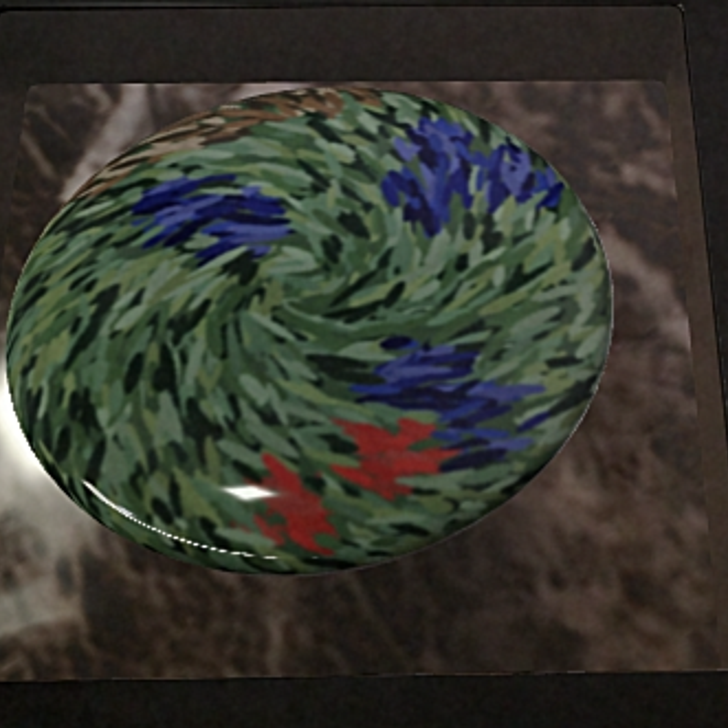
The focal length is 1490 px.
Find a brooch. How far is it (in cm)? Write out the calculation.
Pixel: (322, 355)
Edge pixels: (9, 394), (610, 274)
Span in the image = √((610 − 9)² + (394 − 274)²) = 613 px
Real span ≈ 4.3 cm
Depth = focal length × real span ÷ span in the image = 1490 × 4.3 ÷ 613 = 10.5 cm
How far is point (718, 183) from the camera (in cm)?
11.4
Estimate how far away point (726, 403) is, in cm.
10.6
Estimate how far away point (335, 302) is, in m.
0.104
